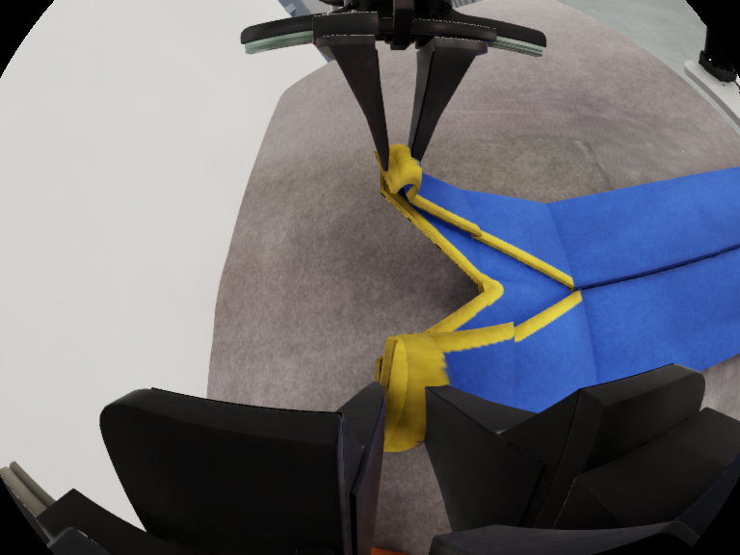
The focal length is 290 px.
* **more distant of the point at (x=534, y=147) / the point at (x=513, y=348):** the point at (x=534, y=147)
* **the point at (x=541, y=353) distance to camera:** 5.5 inches
* **the point at (x=522, y=36) depth estimate:** 4.1 inches
* **range to the point at (x=312, y=100):** 21.9 inches
